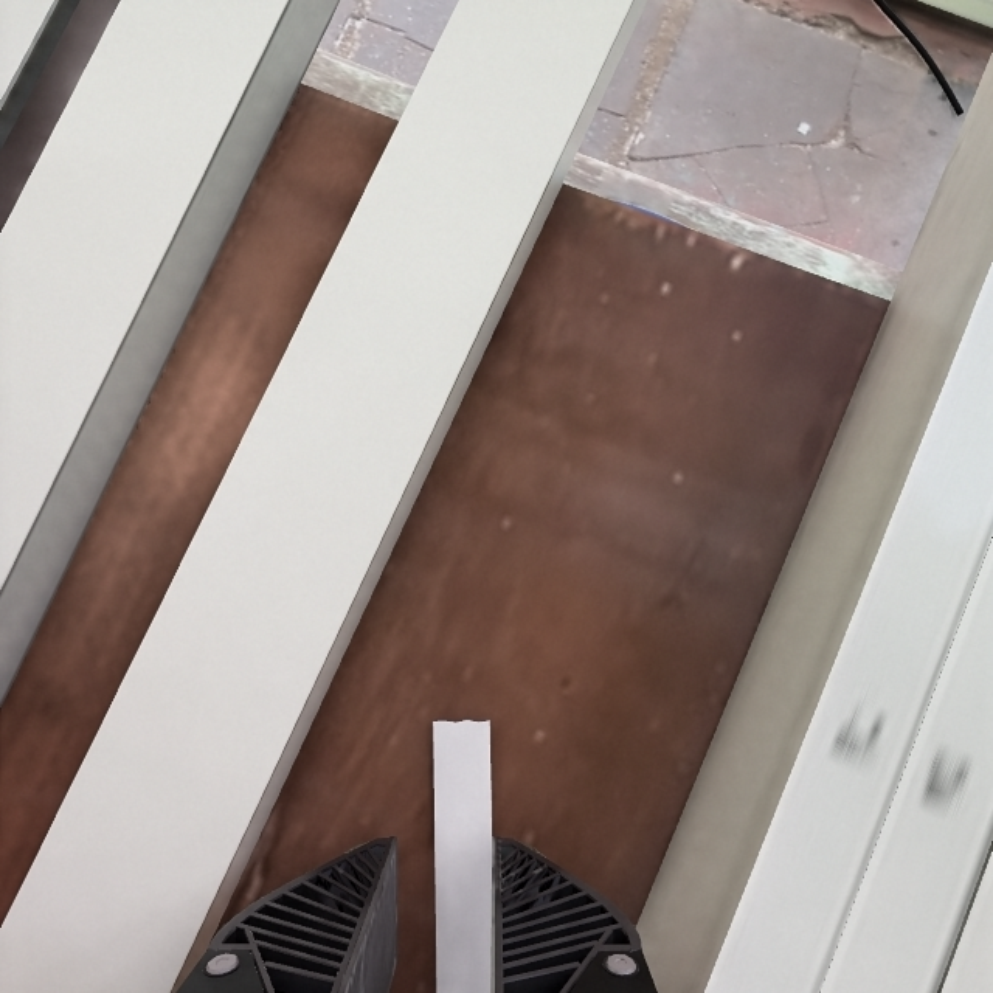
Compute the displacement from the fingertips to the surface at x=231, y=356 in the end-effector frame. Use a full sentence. For the jaws to reach the surface at x=231, y=356, they need to travel 6.0 cm to the left, 13.0 cm up and 1.7 cm forward.
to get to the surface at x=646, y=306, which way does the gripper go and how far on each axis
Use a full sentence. Relative to the gripper's fingertips, the surface at x=646, y=306 is positioned 5.2 cm to the right, 14.3 cm up and 1.4 cm forward.
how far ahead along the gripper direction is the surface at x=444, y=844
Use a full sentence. Counting only the direction the gripper points, the surface at x=444, y=844 is ahead of the jaw tips by 1.3 cm.
